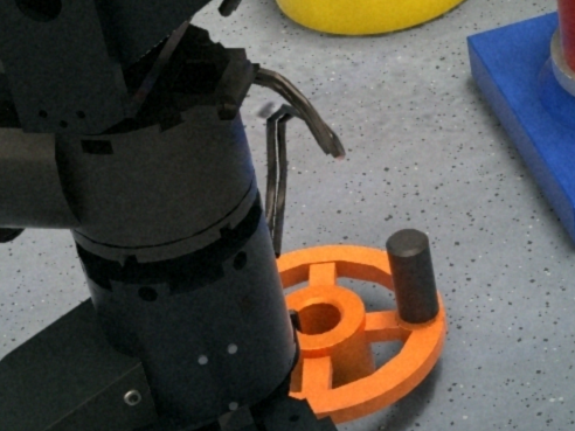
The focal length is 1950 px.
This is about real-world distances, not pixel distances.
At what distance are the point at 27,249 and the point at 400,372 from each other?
0.216 metres

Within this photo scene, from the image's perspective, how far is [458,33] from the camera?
3.076 feet

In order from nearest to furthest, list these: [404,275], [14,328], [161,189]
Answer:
[161,189], [404,275], [14,328]

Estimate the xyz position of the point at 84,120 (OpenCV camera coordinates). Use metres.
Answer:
(-0.053, -0.025, 0.515)

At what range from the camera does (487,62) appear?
86.9 centimetres

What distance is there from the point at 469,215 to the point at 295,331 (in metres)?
0.224

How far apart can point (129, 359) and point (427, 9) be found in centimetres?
40.4

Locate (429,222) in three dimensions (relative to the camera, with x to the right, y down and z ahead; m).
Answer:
(0.060, 0.003, 0.827)

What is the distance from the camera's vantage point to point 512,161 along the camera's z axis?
0.850 meters

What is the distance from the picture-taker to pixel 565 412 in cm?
72.4

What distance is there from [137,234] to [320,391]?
0.186m

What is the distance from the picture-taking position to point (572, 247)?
0.798m

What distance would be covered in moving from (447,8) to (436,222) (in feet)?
0.534

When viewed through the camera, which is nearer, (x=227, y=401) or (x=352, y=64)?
(x=227, y=401)

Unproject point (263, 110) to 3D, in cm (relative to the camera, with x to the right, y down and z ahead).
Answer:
(-1.1, -4.9, 91.4)

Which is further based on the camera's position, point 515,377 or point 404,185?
point 404,185

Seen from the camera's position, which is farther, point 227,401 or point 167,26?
point 227,401

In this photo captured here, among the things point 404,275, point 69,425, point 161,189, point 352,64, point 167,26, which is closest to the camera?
point 167,26

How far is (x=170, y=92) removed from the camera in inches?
21.20

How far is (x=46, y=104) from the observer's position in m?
0.515

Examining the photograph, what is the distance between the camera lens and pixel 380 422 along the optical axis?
0.737 metres

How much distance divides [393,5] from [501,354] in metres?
0.241

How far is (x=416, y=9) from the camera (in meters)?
0.941
